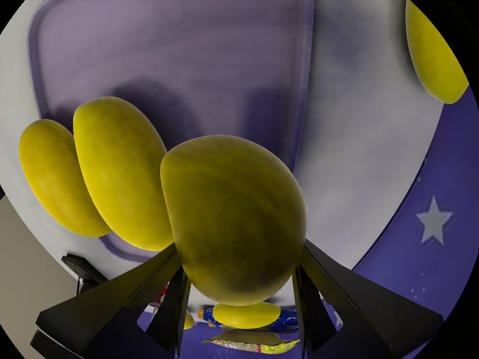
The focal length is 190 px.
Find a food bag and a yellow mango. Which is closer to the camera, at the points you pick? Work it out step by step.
Food bag: at (238, 341), depth ~ 28.7 cm
Yellow mango: at (241, 192), depth ~ 5.2 cm
Compare the depths: 5.2 < 28.7
Closer to the camera: yellow mango
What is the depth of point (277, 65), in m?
0.09
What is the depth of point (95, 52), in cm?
8.2
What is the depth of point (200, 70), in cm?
9.6
